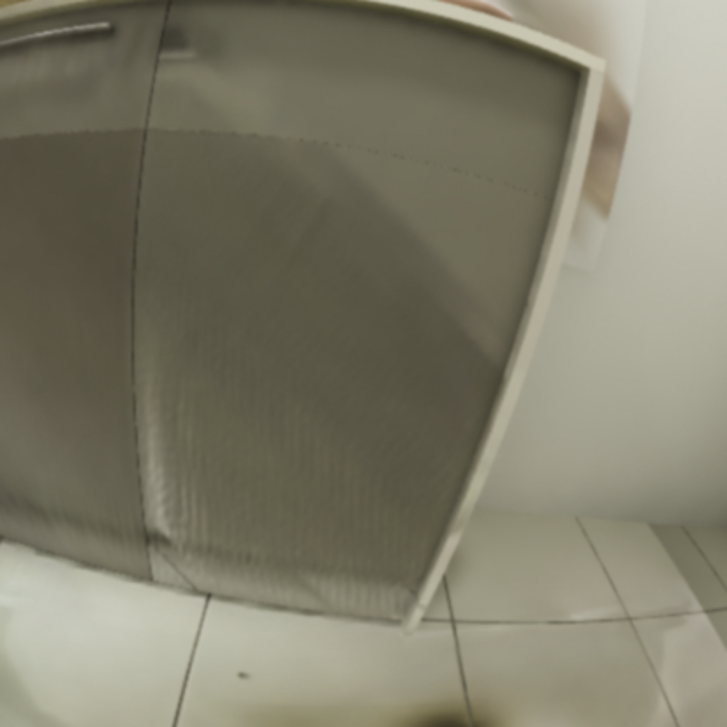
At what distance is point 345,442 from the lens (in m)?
0.579

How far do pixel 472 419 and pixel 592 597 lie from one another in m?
0.679

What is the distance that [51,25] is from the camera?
0.355 m

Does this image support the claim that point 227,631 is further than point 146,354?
Yes

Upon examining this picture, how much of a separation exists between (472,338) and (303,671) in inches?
22.62

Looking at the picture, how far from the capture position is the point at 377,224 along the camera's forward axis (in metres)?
0.479

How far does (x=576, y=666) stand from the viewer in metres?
0.683

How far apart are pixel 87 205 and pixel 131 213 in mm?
63

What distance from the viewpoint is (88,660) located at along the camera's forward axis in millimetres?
511

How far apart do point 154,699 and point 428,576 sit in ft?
1.573

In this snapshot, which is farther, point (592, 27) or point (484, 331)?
point (592, 27)

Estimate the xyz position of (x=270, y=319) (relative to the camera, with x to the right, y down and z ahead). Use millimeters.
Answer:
(-107, -52, 515)

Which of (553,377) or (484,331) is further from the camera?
(553,377)

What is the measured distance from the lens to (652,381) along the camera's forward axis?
39.61 inches

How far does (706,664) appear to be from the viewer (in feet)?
2.221

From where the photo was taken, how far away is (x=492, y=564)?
935 millimetres

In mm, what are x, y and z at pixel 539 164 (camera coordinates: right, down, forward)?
(197, -226, 454)
